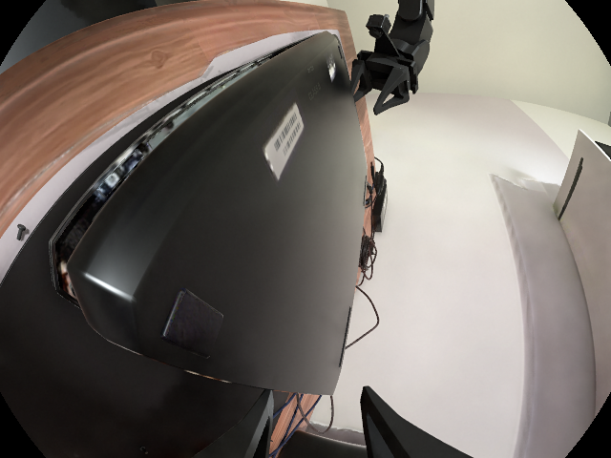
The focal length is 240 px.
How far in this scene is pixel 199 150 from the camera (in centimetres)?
6.4

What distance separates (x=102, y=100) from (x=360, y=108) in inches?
19.60

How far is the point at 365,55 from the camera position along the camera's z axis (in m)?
0.315

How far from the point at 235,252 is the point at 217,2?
0.178 metres

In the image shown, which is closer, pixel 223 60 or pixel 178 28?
pixel 178 28

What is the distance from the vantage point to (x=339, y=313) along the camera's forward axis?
0.210 m

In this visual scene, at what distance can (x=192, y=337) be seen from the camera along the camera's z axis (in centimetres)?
5.4

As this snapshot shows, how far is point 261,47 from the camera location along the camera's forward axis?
0.161 meters

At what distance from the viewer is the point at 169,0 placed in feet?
2.035

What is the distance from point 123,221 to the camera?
4.4cm

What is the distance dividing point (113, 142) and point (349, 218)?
22.2cm

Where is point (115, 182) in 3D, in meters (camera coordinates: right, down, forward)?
(-0.077, -0.019, 0.074)

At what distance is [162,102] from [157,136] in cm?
2.6

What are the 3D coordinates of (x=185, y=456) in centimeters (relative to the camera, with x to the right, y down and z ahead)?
(-9.1, 17.3, 10.5)

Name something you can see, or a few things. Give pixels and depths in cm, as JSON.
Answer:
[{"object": "black laptop back cover", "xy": [217, 240], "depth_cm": 6.8}]

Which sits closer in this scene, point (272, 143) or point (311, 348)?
point (272, 143)

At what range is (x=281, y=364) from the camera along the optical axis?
0.102 metres

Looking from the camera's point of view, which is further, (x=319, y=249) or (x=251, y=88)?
(x=319, y=249)
